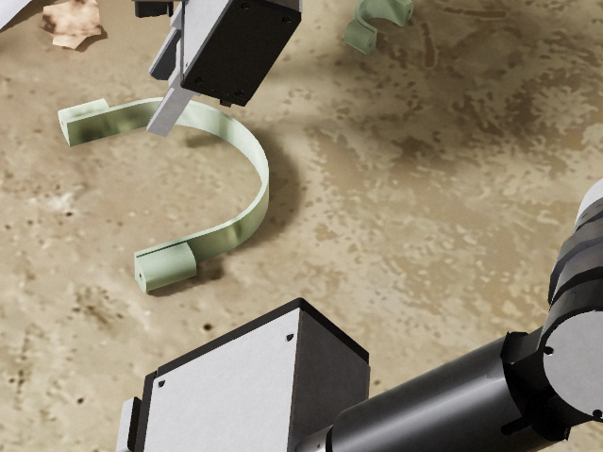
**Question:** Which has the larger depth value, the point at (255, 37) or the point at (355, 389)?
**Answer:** The more distant is the point at (255, 37).

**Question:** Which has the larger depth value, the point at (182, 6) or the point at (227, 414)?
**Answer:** The more distant is the point at (182, 6).

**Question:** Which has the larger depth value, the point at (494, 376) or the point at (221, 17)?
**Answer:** The more distant is the point at (221, 17).

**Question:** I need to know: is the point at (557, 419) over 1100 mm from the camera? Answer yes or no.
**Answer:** No

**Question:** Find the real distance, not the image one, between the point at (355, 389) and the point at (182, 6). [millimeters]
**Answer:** Around 637 mm, point to point.

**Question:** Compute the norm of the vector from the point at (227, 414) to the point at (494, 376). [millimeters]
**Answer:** My estimate is 132 mm.

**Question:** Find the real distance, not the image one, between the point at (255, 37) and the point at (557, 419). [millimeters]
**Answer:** I get 656 mm.

